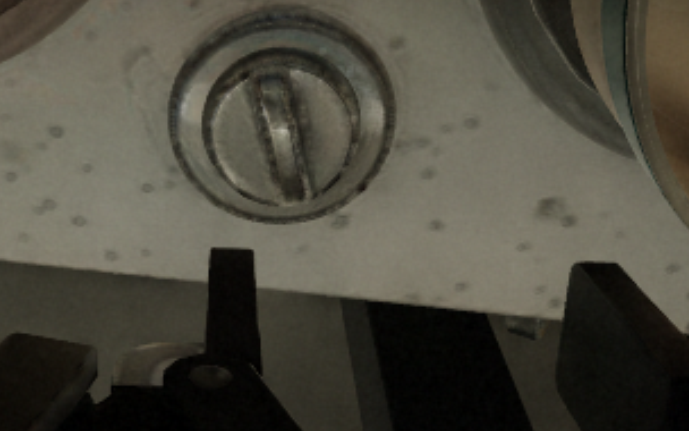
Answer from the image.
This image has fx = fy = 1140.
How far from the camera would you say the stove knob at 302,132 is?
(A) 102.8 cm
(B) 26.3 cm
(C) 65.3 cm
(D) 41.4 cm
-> (B)
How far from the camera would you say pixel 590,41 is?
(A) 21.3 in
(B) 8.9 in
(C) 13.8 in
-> (B)
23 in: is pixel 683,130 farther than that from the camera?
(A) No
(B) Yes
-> (A)
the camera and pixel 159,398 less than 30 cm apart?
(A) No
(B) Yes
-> (B)
